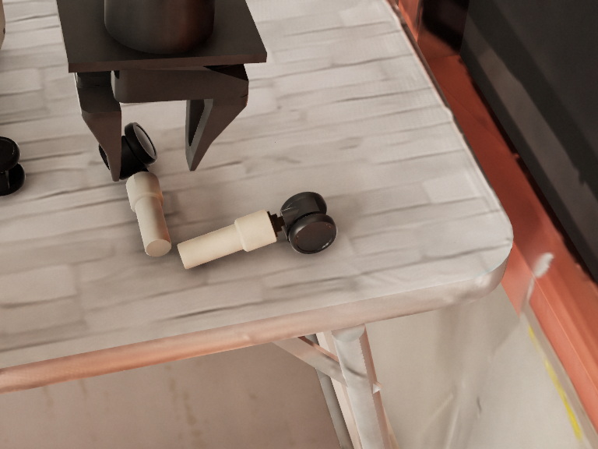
Input: how far is it pixel (582, 291) to the caster wheel @ (302, 235)
I need it in mm.
Output: I get 183 millimeters.
Input: Tell me the distance from the camera to pixel (373, 232). I need it in mm.
Output: 669 millimeters, roughly.
Input: is the caster wheel @ (302, 235) further away than 400 millimeters from cam
Output: Yes
